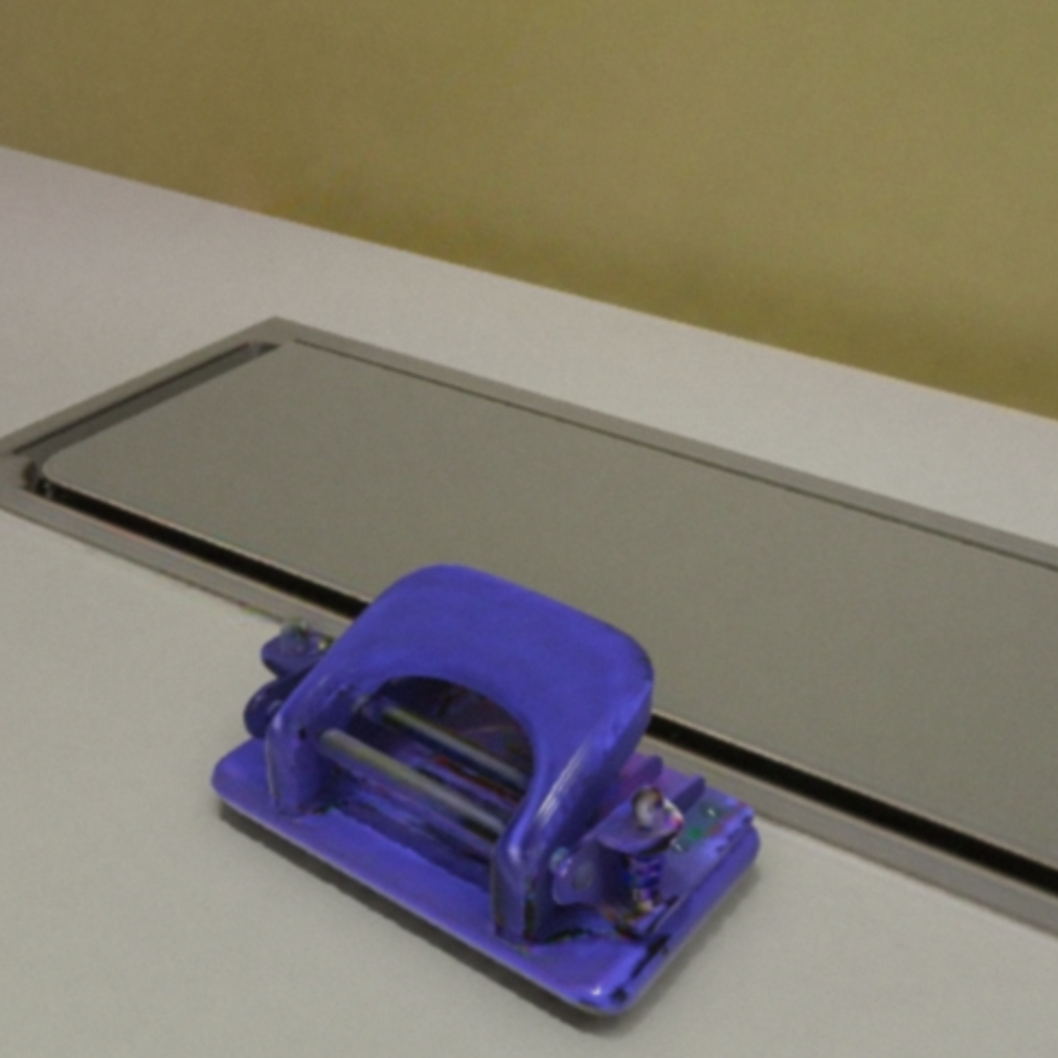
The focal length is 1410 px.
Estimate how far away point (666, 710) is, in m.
0.306
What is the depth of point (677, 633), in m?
0.331
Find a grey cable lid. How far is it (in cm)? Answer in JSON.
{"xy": [341, 481], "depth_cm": 38.4}
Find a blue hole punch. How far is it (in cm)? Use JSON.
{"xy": [477, 699], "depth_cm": 28.6}
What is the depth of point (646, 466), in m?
0.403
